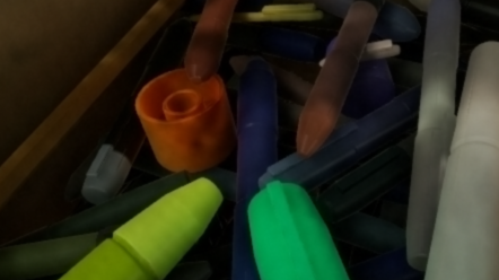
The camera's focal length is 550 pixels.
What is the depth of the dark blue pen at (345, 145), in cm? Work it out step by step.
Real size ≈ 1.0 cm
Opposite edges: (336, 128), (356, 163)
Size in pixels = sqrt((356 - 336)^2 + (163 - 128)^2) = 40 px
Depth = focal length * real size / size in pixels = 550 * 1.0 / 40 = 13.8 cm
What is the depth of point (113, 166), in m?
0.152
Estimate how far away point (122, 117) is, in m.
0.162
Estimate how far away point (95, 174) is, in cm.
14.7
